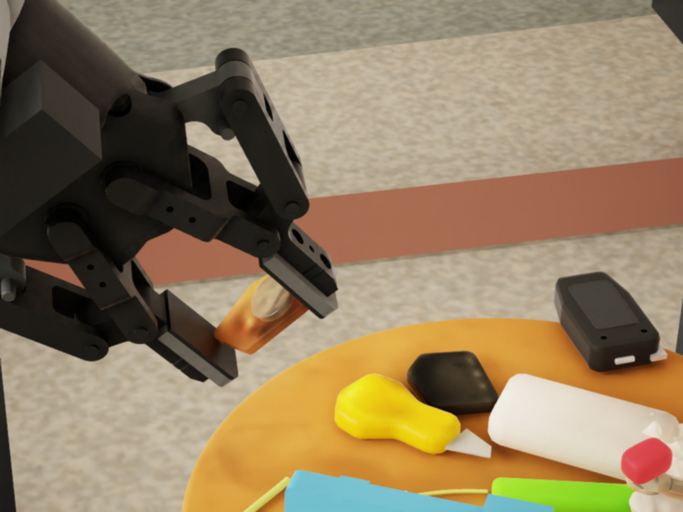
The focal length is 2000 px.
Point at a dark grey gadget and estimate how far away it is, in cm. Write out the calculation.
Location: (607, 327)
Opposite edges: (573, 345), (636, 302)
Size in the image = √((636 - 573)² + (345 - 302)²) = 76 px
Actual size ≈ 4.0 cm
Depth = focal length × actual size / size in the image = 2000 × 4.0 / 76 = 105.3 cm
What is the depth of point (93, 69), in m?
0.640
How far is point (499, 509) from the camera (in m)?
0.769
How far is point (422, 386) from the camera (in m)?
0.986
